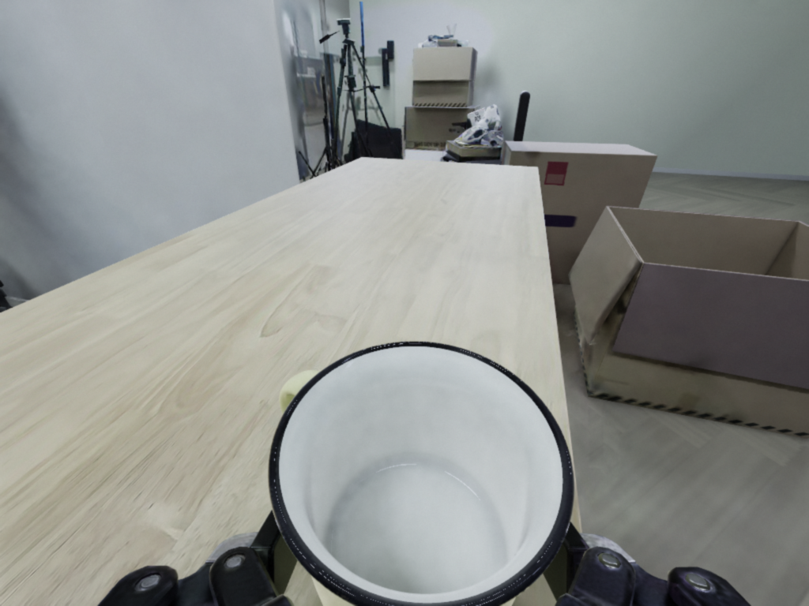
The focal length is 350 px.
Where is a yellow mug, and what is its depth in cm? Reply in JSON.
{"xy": [420, 454], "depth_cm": 18.7}
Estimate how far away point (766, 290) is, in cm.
85.7
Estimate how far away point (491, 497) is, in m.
0.164
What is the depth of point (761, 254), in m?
1.268
